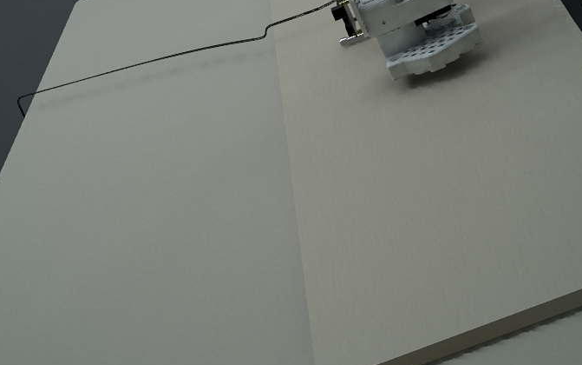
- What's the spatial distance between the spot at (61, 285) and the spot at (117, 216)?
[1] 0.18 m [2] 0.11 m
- 2
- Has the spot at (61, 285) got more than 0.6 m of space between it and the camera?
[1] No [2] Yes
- 2
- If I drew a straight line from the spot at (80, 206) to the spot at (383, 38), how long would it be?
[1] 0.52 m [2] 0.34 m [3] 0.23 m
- 2
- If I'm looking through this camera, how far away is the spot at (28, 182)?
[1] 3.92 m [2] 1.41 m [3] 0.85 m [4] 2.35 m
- 2
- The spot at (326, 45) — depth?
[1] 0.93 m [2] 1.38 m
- 2
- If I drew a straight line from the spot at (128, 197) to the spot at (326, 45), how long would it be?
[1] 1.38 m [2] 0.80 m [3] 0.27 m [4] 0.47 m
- 3
